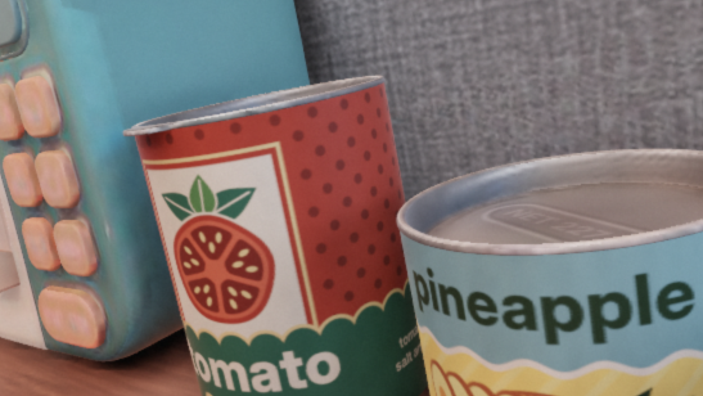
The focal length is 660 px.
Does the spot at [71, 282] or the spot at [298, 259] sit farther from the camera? spot at [71, 282]
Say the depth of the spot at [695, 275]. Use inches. 3.8
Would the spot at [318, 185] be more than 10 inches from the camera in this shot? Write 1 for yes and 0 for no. 0
